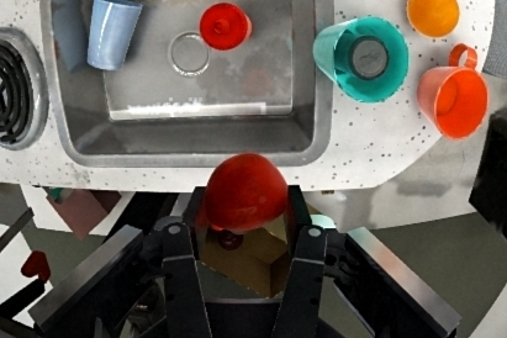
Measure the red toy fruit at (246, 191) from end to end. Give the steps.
Real span ≈ 4.0 cm
Opposite edges: (206, 191), (287, 191)
Span in the image = 287 - 206 = 81 px
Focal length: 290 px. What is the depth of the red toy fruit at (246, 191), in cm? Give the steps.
Distance from the camera = focal length × real span / span in the image = 290 × 4.0 / 81 = 14.3 cm
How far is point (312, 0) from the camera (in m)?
0.195
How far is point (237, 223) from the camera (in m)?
0.131
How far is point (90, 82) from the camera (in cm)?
26.7
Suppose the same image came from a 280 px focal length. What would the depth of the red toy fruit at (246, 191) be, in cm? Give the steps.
Distance from the camera = focal length × real span / span in the image = 280 × 4.0 / 81 = 13.8 cm
